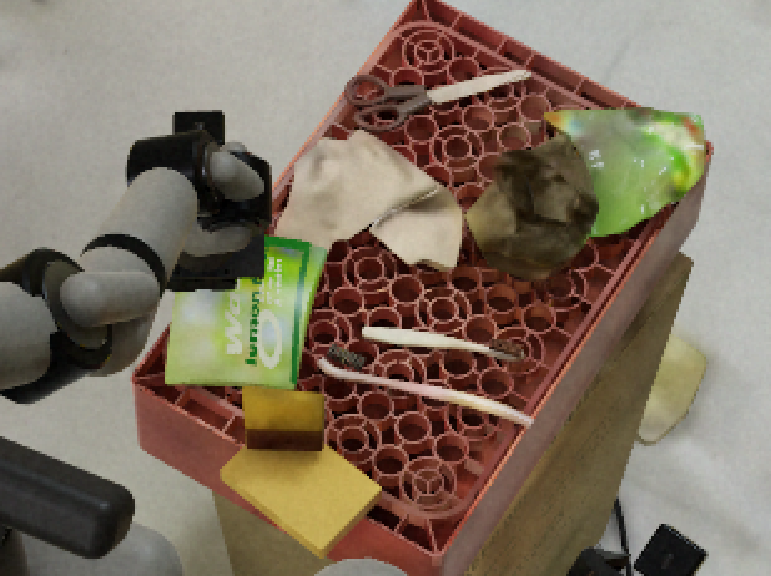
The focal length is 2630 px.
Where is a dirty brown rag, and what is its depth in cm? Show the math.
Position in the image: (545, 218)
Opposite edges: (476, 239), (592, 182)
Size in pixels = sqrt((592 - 476)**2 + (239 - 182)**2) = 129 px
Actual size ~ 11.4 cm
Distance = focal length * actual size / size in pixels = 2630 * 11.4 / 129 = 232.4 cm
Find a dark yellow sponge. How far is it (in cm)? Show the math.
Position in the image: (278, 412)
Opposite edges: (244, 418), (326, 418)
Size in pixels = 326 - 244 = 82 px
Actual size ~ 6.6 cm
Distance = focal length * actual size / size in pixels = 2630 * 6.6 / 82 = 211.7 cm
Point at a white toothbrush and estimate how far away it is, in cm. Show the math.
Position in the image: (495, 345)
Opposite edges: (363, 329), (523, 352)
Size in pixels = sqrt((523 - 363)**2 + (352 - 329)**2) = 162 px
Actual size ~ 13.5 cm
Distance = focal length * actual size / size in pixels = 2630 * 13.5 / 162 = 219.2 cm
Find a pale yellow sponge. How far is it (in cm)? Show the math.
Position in the image: (315, 482)
Opposite edges: (257, 449), (354, 525)
Size in pixels = sqrt((354 - 257)**2 + (525 - 449)**2) = 123 px
Actual size ~ 10.2 cm
Distance = focal length * actual size / size in pixels = 2630 * 10.2 / 123 = 218.1 cm
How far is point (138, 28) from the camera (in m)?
3.077
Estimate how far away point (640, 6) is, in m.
3.106
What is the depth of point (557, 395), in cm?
220.9
